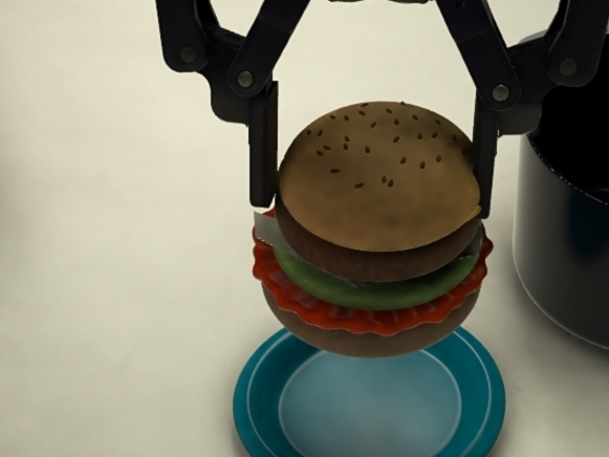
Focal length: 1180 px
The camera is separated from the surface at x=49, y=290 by 511 millimetres.
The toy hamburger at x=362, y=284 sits 376 millimetres from the camera.
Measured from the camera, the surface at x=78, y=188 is 564 millimetres away.
